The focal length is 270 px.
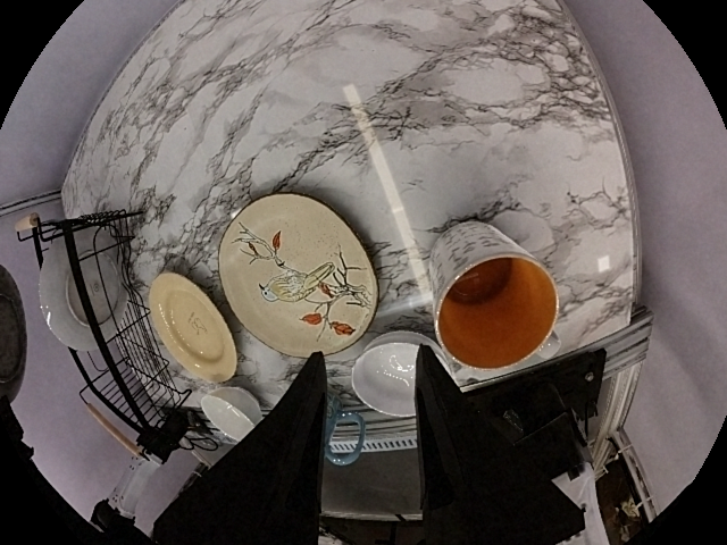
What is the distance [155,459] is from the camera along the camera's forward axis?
38.3 centimetres

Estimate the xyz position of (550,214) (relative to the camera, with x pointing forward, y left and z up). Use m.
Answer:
(0.228, -0.194, 0.061)

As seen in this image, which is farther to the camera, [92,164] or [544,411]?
[92,164]

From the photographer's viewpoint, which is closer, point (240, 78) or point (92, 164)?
point (240, 78)

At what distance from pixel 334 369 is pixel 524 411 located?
0.257 m

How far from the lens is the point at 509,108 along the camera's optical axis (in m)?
0.202

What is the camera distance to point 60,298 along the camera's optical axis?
0.688ft

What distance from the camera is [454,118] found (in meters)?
0.219

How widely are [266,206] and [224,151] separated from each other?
0.333 feet

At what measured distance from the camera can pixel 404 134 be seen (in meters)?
0.234

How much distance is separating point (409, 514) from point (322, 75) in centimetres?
92.0

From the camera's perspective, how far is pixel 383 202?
262 mm

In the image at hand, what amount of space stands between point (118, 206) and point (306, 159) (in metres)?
0.405

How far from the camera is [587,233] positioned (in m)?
0.223

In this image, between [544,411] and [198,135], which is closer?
[544,411]

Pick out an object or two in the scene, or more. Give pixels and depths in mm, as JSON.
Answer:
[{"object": "yellow plate", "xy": [199, 326], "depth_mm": 376}, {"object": "white mug", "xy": [478, 267], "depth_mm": 253}, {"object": "black wire dish rack", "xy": [80, 279], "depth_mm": 216}, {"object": "beige plate", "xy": [325, 296], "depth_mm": 301}, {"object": "blue mug", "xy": [332, 396], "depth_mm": 348}, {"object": "white bowl", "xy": [227, 410], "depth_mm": 407}]

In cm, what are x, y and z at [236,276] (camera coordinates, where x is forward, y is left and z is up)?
(31.1, 15.8, -0.5)

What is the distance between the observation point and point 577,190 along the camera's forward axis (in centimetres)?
21.2
